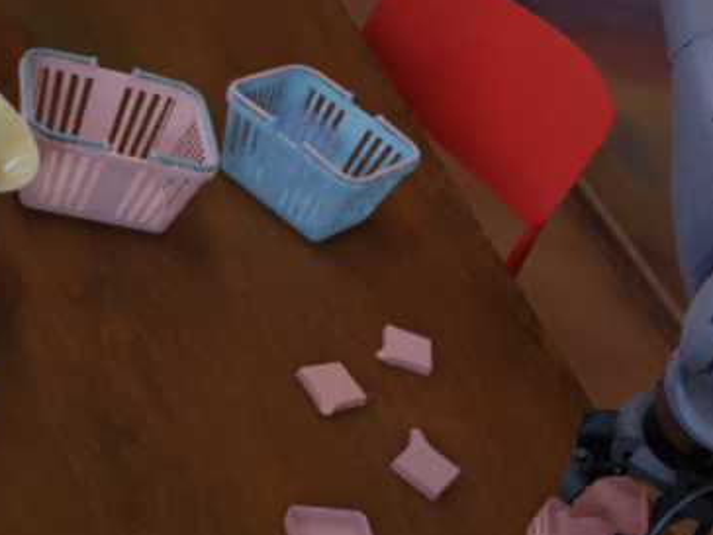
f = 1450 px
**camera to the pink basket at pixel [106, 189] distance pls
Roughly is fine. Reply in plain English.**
From the viewpoint of this photo, the pink basket at pixel [106, 189] is 1.2 m away.

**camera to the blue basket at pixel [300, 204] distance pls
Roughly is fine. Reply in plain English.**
From the viewpoint of this photo, the blue basket at pixel [300, 204] is 1.3 m away.

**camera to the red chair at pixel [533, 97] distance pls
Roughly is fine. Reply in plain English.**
From the viewpoint of this photo, the red chair at pixel [533, 97] is 1.8 m away.

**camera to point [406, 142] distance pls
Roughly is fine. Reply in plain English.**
From the viewpoint of this photo, point [406, 142] is 1.3 m away.

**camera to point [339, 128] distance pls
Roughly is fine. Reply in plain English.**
From the viewpoint of this photo, point [339, 128] is 1.4 m away.

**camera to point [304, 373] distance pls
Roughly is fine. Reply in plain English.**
From the viewpoint of this photo, point [304, 373] is 1.1 m away.

